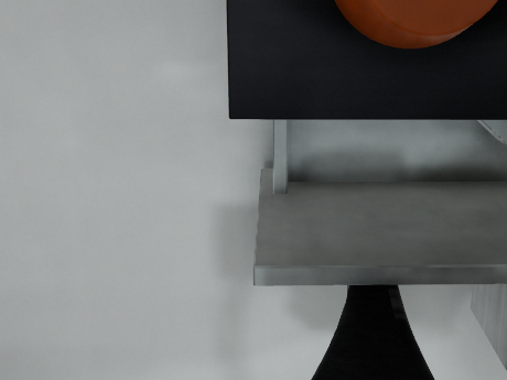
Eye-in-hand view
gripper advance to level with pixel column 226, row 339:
27 millimeters
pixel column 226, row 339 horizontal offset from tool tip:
left: 61 millimeters
